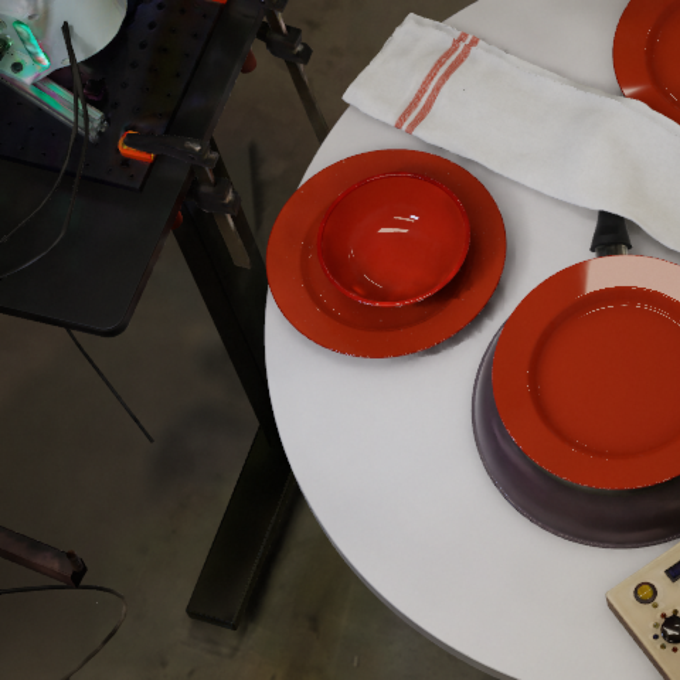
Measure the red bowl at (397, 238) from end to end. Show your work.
Actual size ≈ 16.3 cm
Opposite edges: (324, 274), (463, 204)
Size in the image = √((463 - 324)² + (274 - 204)²) = 156 px
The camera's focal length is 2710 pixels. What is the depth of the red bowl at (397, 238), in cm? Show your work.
Distance from the camera = focal length × actual size / size in the image = 2710 × 16.3 / 156 = 283.2 cm
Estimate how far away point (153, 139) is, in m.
2.771
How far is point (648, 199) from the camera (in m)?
2.881
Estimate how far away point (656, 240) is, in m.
2.857
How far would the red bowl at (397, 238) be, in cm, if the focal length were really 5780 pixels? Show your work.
Distance from the camera = focal length × actual size / size in the image = 5780 × 16.3 / 156 = 603.9 cm
